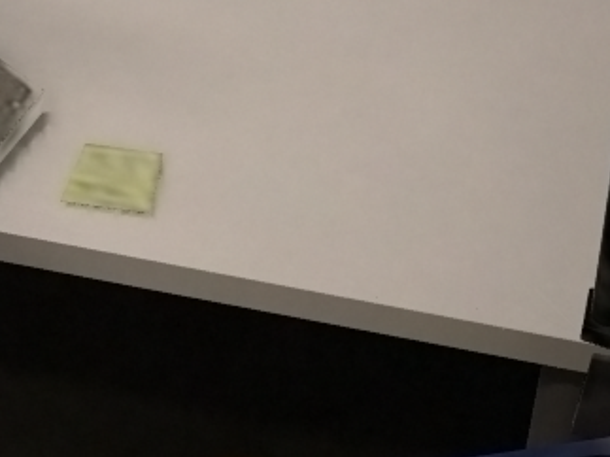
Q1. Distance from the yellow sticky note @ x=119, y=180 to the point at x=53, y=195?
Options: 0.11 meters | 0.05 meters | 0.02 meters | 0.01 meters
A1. 0.05 meters

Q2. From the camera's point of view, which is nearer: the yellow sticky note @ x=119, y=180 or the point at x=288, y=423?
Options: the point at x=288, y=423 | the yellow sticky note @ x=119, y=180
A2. the yellow sticky note @ x=119, y=180

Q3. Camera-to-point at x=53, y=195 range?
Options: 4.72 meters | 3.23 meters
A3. 3.23 meters

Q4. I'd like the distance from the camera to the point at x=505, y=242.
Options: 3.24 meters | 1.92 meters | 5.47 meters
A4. 3.24 meters

